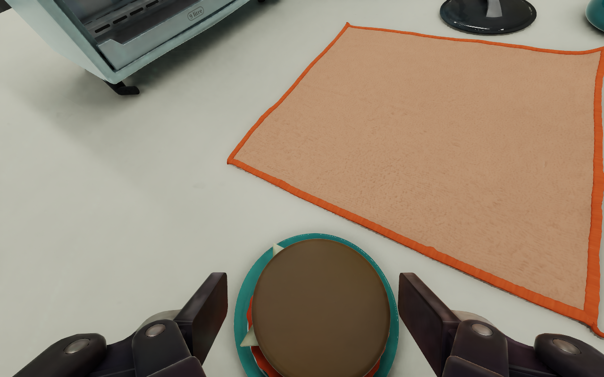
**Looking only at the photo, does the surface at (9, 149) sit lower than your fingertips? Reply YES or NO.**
NO

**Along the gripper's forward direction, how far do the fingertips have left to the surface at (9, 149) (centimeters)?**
17.5 cm

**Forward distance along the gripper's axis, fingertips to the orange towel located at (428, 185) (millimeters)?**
72 mm

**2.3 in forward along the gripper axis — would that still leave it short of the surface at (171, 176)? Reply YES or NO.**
YES

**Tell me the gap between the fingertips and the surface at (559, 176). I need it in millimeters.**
206 mm

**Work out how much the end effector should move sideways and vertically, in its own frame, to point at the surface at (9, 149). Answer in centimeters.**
35.8 cm to the left, then 7.4 cm up

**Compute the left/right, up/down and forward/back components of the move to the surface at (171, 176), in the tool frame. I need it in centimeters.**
13.2 cm to the left, then 4.5 cm up, then 11.4 cm forward

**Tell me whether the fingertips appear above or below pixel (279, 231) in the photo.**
below

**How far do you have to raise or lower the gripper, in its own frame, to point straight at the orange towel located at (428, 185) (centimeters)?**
4.1 cm up

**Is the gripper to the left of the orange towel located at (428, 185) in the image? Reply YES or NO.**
YES

